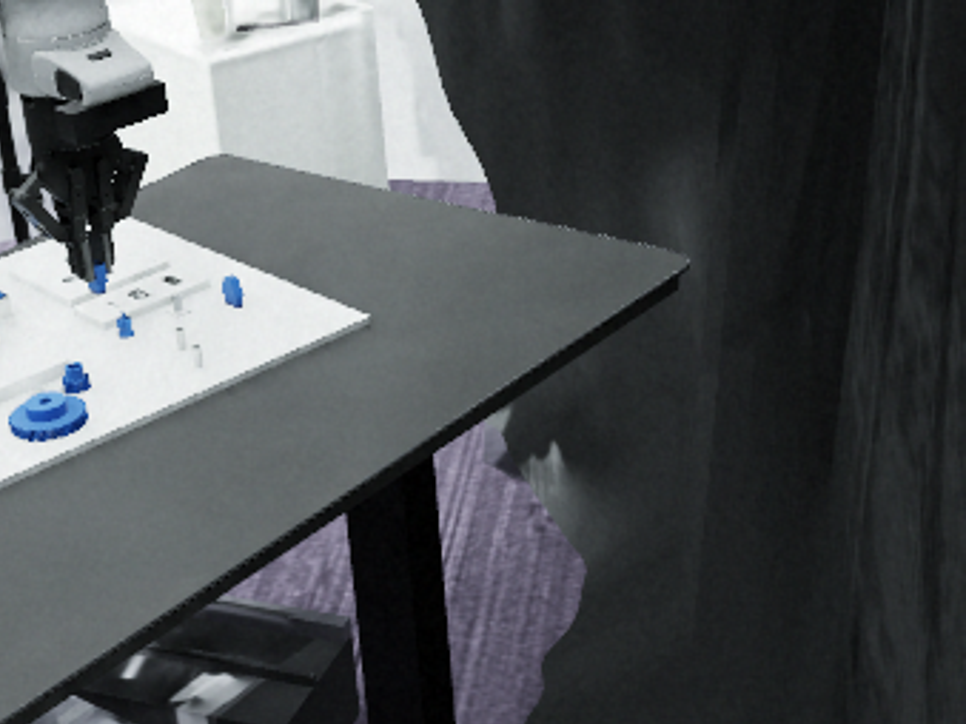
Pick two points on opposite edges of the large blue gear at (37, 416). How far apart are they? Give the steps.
Actual size ~ 6.5 cm
Edge pixels: (8, 416), (87, 416)
Size in the image = 87 - 8 = 79 px
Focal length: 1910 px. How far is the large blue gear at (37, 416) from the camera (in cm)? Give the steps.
Depth = focal length * actual size / size in the image = 1910 * 6.5 / 79 = 157.2 cm
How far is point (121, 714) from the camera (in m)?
2.275
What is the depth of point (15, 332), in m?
1.651
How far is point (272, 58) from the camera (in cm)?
306.0
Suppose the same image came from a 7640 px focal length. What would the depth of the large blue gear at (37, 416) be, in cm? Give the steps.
Depth = focal length * actual size / size in the image = 7640 * 6.5 / 79 = 628.6 cm
